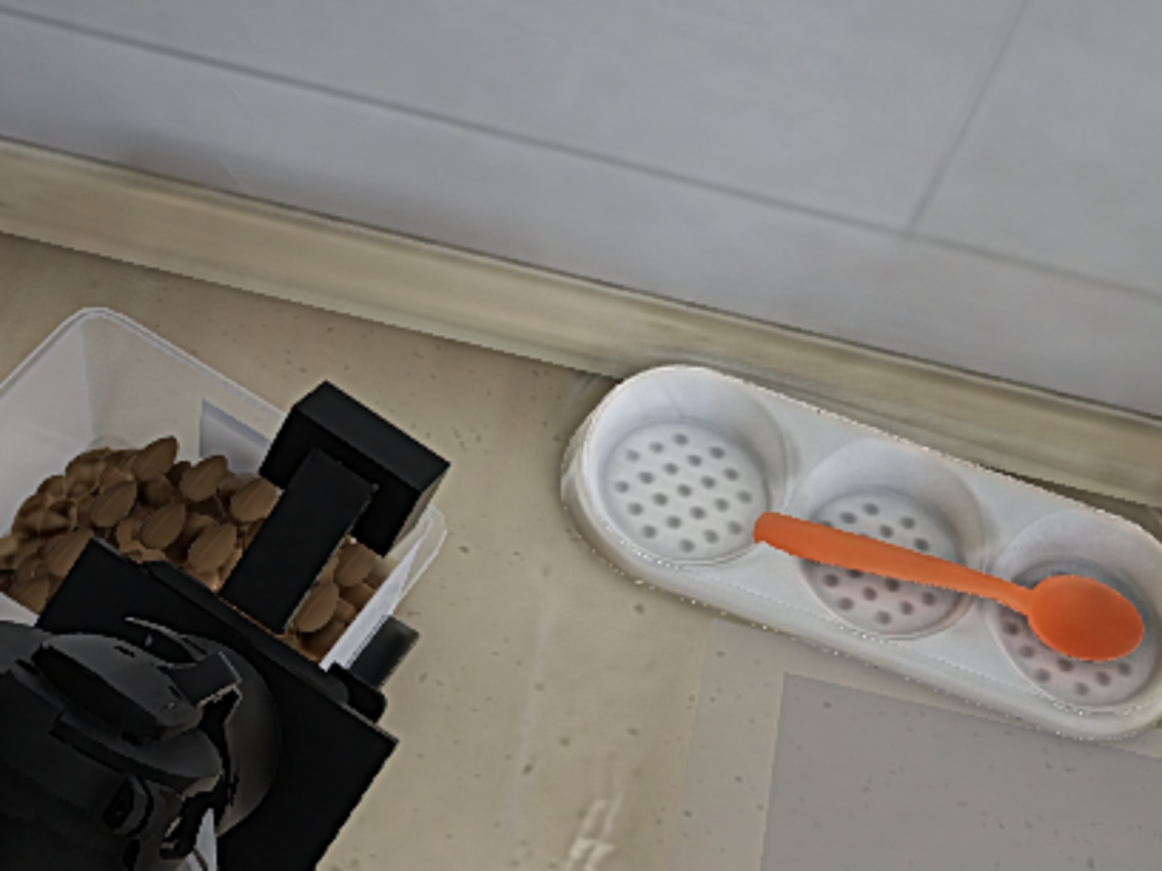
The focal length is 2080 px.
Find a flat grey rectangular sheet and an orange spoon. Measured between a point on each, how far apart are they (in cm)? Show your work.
Flat grey rectangular sheet: pixel (981, 815), depth: about 83.8 cm
Orange spoon: pixel (1112, 619), depth: about 90.2 cm
Gap in the image plane: about 10.1 cm
Depth gap = 90.2 - 83.8 = 6.4 cm
Total distance = sqrt(gap in the image plane^2 + depth gap^2) = sqrt(10.1^2 + 6.4^2) = 12.0 cm
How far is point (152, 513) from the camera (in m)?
0.795
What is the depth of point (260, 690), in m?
0.566
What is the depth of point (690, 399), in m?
0.916
